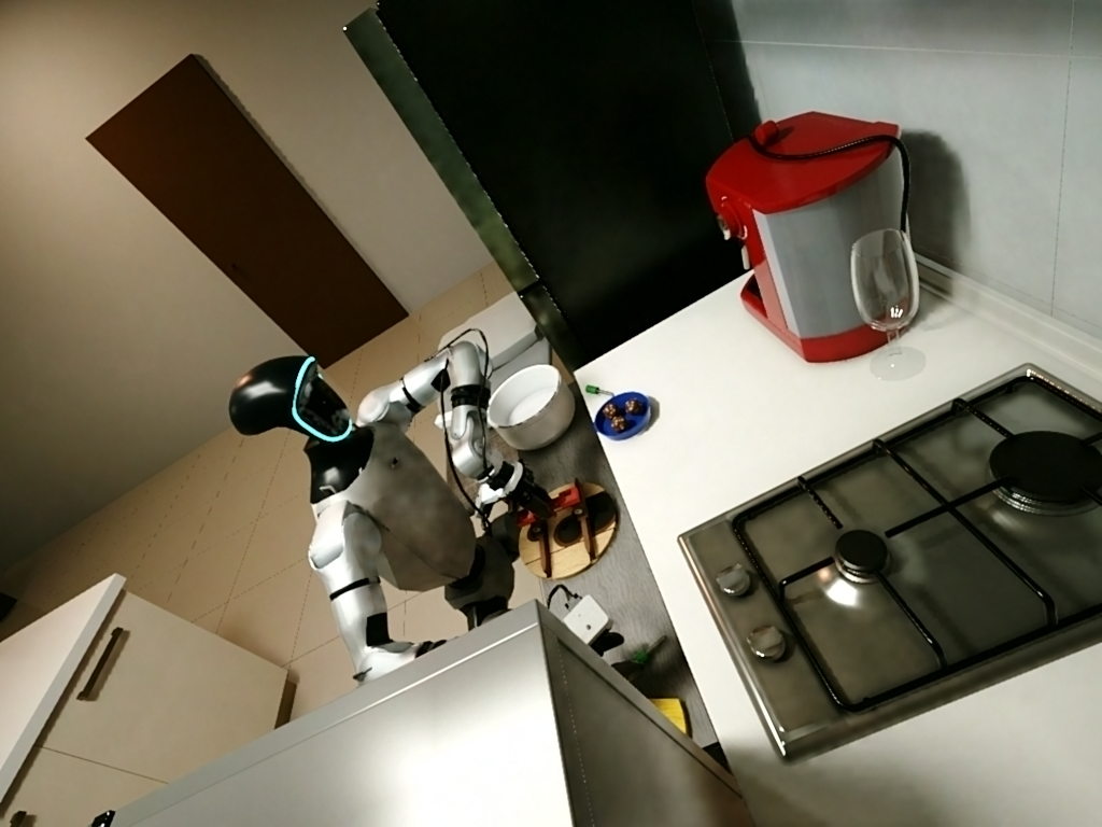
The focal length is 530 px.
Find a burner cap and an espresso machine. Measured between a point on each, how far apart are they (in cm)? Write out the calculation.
Burner cap: pixel (855, 555), depth ~ 57.6 cm
Espresso machine: pixel (775, 184), depth ~ 69.1 cm
Gap across the image ~ 44.9 cm
Depth gap = 69.1 - 57.6 = 11.5 cm
Straight-line distance = sqrt(gap across the image**2 + depth gap**2) = sqrt(44.9**2 + 11.5**2) = 46.3 cm
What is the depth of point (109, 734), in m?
1.465
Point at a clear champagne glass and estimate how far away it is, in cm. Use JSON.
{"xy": [875, 285], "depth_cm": 64.5}
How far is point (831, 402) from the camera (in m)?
0.767
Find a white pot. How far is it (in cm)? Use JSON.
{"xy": [538, 392], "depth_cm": 128.6}
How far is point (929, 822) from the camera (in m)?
0.440
